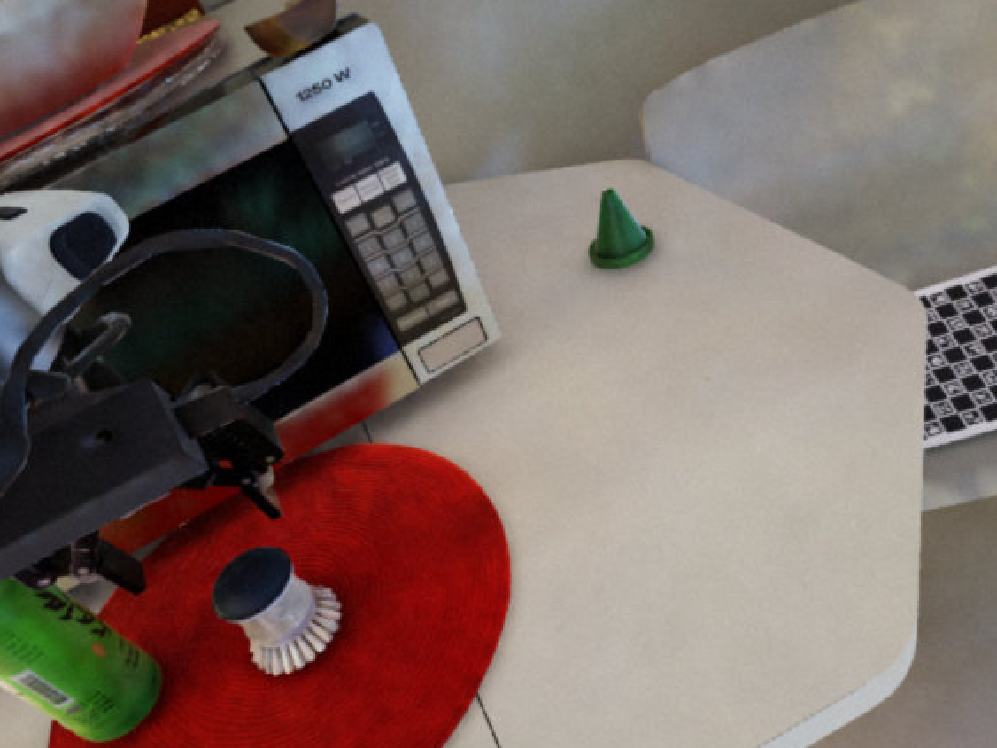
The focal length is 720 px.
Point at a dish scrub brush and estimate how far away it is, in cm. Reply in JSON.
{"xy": [271, 599], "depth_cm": 46.6}
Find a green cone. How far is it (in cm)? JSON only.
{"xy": [617, 222], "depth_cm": 72.2}
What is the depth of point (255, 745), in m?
0.473
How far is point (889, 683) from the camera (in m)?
0.391
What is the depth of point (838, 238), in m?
0.955
